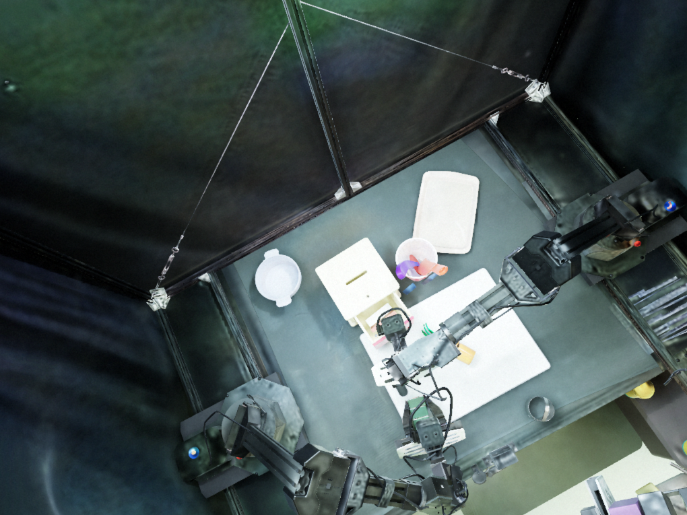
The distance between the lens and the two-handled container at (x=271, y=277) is 1213 mm.
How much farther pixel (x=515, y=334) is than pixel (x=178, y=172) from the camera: 222 mm.
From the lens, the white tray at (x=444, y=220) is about 1190 mm away.
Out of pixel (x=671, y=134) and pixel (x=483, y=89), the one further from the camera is pixel (x=483, y=89).
